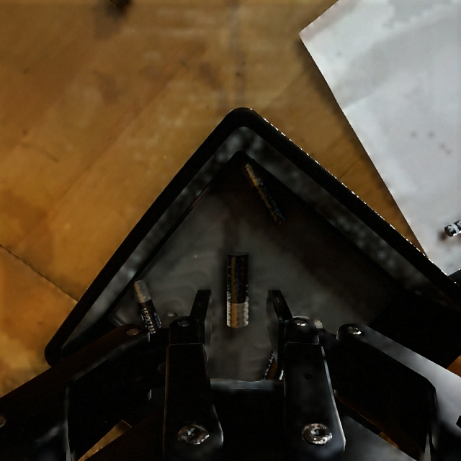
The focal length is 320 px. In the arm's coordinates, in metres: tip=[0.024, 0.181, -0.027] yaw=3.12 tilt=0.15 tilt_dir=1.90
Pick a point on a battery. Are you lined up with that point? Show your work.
Battery: pixel (242, 265)
Spot straight below the gripper: (234, 280)
Gap right in the picture ~ 0.005 m
Gap up in the picture ~ 0.009 m
Picture right, in the arm's axes = (cos(yaw), sin(yaw)) = (cos(3.12), sin(3.12)) = (-1.000, 0.022)
Picture up, in the arm's axes = (-sin(yaw), cos(yaw)) = (-0.022, -1.000)
Move = gap right * picture right + gap up * picture up = 0.005 * (-1.000, 0.022) + 0.009 * (-0.022, -1.000) = (-0.005, -0.009) m
Target = tip + move = (0.024, 0.181) + (-0.005, -0.009) = (0.019, 0.172) m
Length of the move = sqrt((-0.005)**2 + (-0.009)**2) = 0.010 m
Lined up (within 0.02 m)? 0.010 < 0.02, so yes
